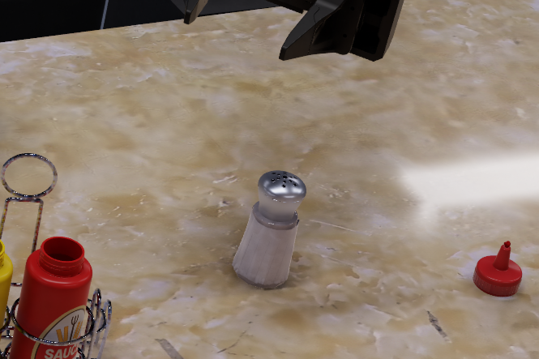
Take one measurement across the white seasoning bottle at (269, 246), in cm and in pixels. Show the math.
Actual size: about 4.2 cm
Edge pixels: (241, 239), (292, 253)
Size in the image = sqrt((292 - 241)^2 + (253 - 239)^2) = 53 px
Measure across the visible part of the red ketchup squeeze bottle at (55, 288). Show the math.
Actual size: about 4.6 cm
Edge pixels: (22, 282), (88, 295)
Size in the image = sqrt((88 - 22)^2 + (295 - 282)^2) = 67 px
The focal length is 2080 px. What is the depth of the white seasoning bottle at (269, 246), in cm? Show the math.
Distance from the camera = focal length * actual size / size in the image = 2080 * 4.2 / 53 = 164.8 cm
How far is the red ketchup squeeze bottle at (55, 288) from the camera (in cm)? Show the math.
Distance from the camera = focal length * actual size / size in the image = 2080 * 4.6 / 67 = 142.8 cm
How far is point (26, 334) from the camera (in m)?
1.43
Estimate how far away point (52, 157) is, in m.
1.75
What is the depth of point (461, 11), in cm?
209.4
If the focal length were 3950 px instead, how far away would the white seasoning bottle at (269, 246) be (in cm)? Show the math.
Distance from the camera = focal length * actual size / size in the image = 3950 * 4.2 / 53 = 313.0 cm
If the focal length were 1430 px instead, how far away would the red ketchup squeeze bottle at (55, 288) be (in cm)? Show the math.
Distance from the camera = focal length * actual size / size in the image = 1430 * 4.6 / 67 = 98.2 cm
